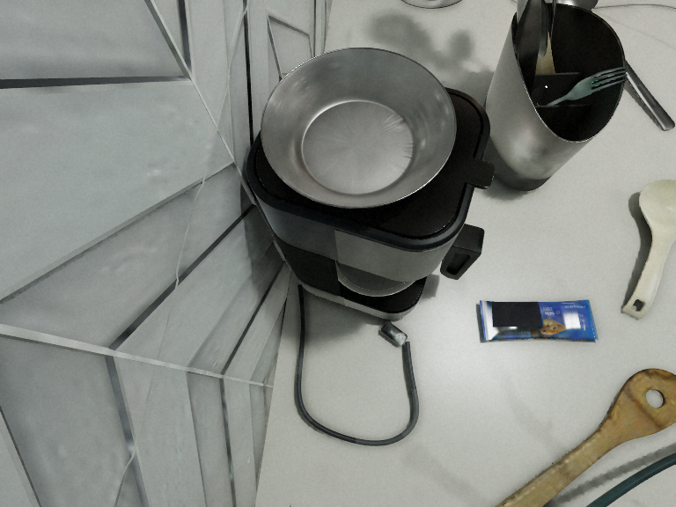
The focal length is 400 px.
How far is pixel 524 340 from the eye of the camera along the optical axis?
49.1 centimetres

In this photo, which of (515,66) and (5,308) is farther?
(515,66)

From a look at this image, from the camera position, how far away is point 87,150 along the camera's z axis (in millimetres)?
147

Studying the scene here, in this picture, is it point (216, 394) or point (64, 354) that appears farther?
point (216, 394)

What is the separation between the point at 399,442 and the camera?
0.458 metres

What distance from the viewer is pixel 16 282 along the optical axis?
0.122 metres

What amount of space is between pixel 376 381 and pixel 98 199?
39.7 centimetres

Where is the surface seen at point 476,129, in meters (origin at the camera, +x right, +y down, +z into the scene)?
(0.105, -0.093, 0.302)

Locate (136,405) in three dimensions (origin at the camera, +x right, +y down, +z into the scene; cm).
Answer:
(-9.7, 7.3, 19.3)

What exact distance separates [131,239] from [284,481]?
377 mm

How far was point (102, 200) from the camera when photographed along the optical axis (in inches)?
6.20

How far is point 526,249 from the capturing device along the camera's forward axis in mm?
532

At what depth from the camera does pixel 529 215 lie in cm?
54.9

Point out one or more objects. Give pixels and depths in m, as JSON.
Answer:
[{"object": "blue packet", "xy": [527, 319], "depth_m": 0.486}, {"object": "fork", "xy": [587, 85], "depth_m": 0.454}, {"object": "cream serving spoon", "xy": [656, 199], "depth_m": 0.539}, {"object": "wooden turner", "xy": [624, 422], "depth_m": 0.445}, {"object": "small metal bowl", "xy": [323, 118], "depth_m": 0.310}]

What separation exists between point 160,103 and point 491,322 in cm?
43.2

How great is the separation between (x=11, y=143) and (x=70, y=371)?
8.4 cm

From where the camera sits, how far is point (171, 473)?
0.235 m

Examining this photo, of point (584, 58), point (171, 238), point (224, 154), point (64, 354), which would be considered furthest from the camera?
point (584, 58)
